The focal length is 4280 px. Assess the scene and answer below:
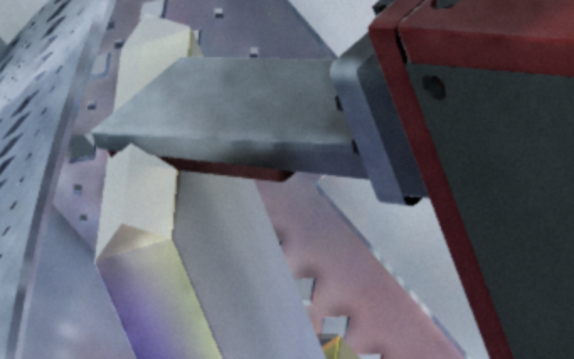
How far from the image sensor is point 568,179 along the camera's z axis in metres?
0.634

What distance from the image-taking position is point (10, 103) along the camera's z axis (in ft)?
2.804

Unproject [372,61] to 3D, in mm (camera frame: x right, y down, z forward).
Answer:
(13, -18, 657)

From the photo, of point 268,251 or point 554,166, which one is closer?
point 554,166

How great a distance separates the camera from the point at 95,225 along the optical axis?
962mm

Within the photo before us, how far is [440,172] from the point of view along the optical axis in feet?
2.142

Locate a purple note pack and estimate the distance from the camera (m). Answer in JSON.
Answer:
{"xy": [197, 231], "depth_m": 0.714}

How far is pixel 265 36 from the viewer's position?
95.4 cm

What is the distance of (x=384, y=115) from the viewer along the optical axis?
0.658 metres

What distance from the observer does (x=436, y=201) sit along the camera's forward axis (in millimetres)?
657

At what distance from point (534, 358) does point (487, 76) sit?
54 millimetres

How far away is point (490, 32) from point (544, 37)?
1.1 centimetres

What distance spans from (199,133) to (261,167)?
13 millimetres

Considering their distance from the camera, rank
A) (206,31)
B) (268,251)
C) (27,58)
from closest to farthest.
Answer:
(268,251)
(27,58)
(206,31)

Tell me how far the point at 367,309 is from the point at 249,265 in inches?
9.03

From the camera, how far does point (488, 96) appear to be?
63.5 centimetres

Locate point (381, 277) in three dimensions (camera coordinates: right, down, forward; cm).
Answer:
(2.1, 2.2, 97.4)

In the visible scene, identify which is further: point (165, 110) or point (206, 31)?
point (206, 31)
